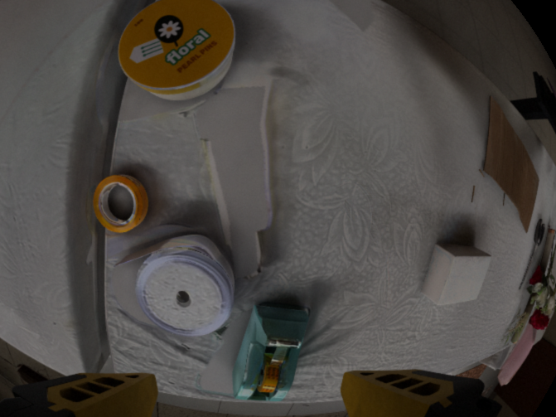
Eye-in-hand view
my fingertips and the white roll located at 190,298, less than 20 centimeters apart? Yep
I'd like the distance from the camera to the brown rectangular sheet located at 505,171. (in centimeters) 18.9 centimeters
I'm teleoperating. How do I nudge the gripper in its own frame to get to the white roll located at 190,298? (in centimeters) 4.5 centimeters to the left, 1.9 centimeters up, 8.6 centimeters forward
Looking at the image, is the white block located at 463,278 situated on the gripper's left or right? Right
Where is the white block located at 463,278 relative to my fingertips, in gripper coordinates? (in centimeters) 25.0 centimeters to the right, 1.5 centimeters up, 9.2 centimeters forward
